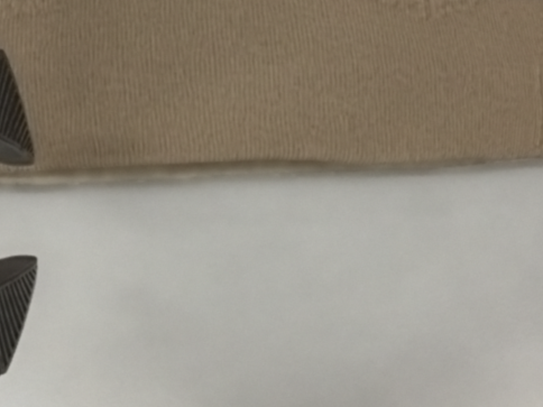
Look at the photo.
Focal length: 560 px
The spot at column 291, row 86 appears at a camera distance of 0.225 metres.
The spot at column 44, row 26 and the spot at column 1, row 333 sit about 0.128 metres from each other.
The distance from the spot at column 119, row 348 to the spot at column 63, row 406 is 0.044 metres.
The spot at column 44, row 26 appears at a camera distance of 0.208 metres.
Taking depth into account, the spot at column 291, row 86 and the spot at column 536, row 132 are 0.124 metres apart.
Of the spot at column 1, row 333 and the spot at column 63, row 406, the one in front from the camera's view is the spot at column 1, row 333.
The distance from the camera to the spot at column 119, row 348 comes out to 0.249 metres.
